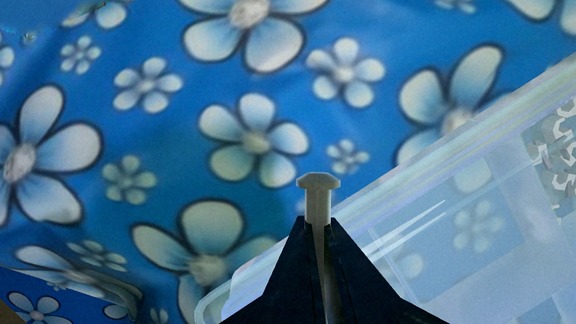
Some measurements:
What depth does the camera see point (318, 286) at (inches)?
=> 1.9 in
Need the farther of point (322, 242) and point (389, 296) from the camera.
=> Point (322, 242)
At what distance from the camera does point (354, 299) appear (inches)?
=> 1.8 in
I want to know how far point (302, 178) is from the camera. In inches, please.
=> 2.7 in
